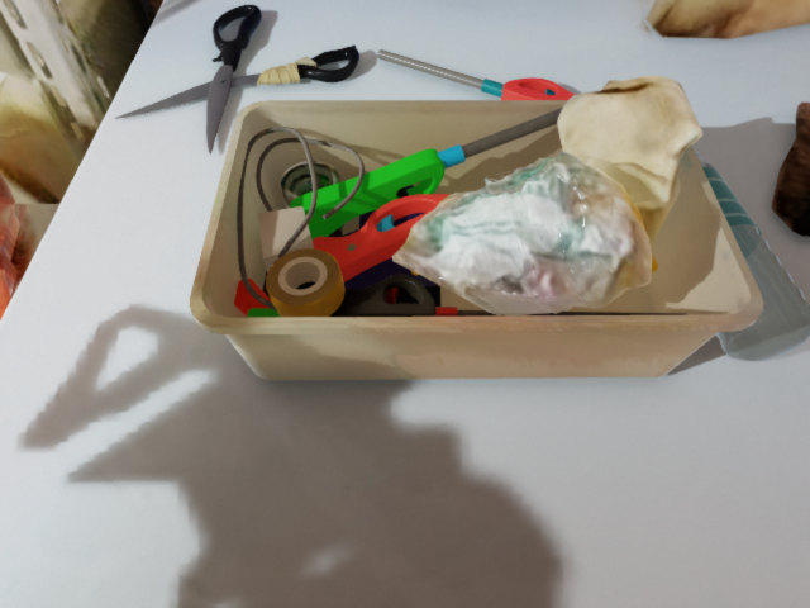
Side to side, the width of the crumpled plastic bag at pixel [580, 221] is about 10.9 centimetres.
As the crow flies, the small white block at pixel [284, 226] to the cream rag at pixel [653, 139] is 22.8 centimetres.
